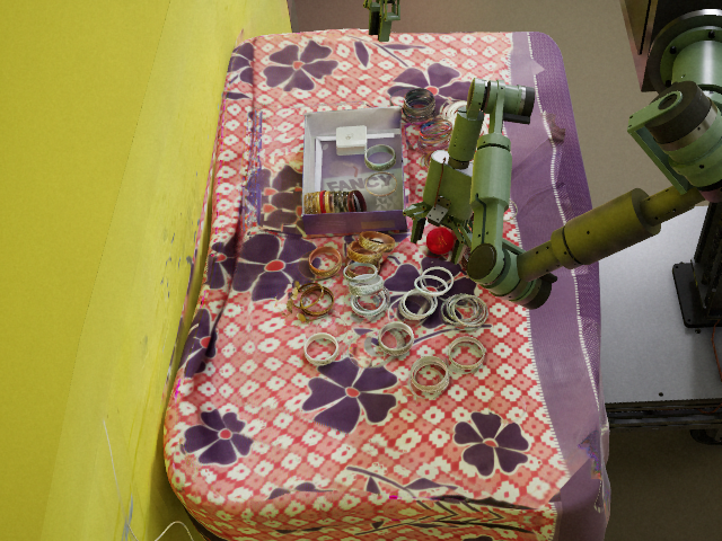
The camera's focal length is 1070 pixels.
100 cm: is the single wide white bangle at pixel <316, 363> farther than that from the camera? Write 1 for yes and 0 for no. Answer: 1
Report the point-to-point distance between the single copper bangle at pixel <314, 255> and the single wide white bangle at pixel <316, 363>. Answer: 25 cm
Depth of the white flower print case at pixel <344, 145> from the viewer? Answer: 224 cm
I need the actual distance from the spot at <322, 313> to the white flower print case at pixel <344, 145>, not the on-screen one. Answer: 41 cm
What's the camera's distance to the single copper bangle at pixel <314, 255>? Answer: 210 cm
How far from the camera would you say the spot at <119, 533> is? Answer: 167 cm
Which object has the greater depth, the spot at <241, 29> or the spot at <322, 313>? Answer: the spot at <241, 29>
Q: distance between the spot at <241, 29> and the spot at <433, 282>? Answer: 90 cm
